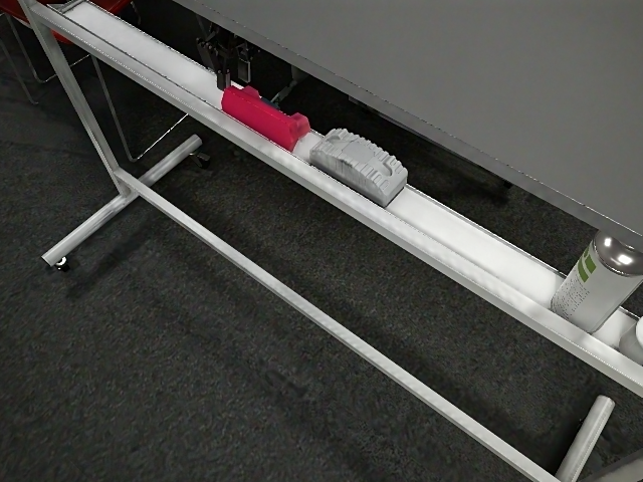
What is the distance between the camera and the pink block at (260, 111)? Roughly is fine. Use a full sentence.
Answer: Looking through the camera, the pink block at (260, 111) is about 0.8 metres away.
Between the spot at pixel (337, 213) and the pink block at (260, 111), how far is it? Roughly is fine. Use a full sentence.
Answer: The spot at pixel (337, 213) lies at a distance from the pink block at (260, 111) of about 0.8 metres.
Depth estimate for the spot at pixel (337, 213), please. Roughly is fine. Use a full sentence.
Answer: The spot at pixel (337, 213) sits 1.6 metres from the camera.
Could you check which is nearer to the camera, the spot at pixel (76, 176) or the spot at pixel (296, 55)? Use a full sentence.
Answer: Between the spot at pixel (76, 176) and the spot at pixel (296, 55), the one more in the foreground is the spot at pixel (296, 55).
